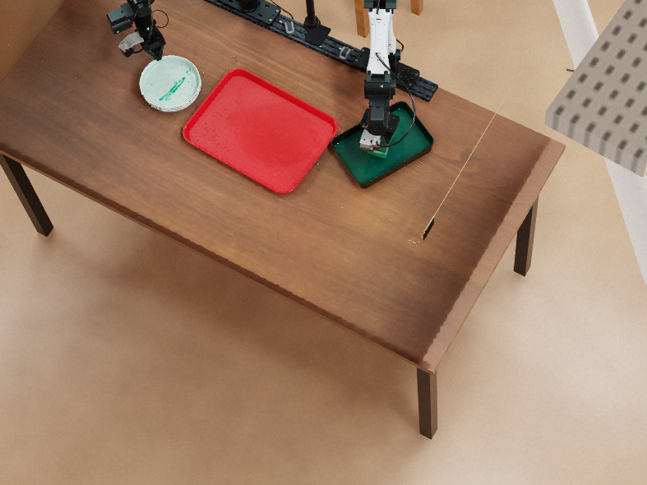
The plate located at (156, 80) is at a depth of 463 cm.
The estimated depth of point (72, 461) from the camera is 495 cm.
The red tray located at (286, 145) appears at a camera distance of 452 cm.
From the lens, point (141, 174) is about 452 cm away.
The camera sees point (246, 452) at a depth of 492 cm.
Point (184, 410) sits 500 cm from the camera.
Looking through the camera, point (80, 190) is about 451 cm away.
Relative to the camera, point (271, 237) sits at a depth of 440 cm.
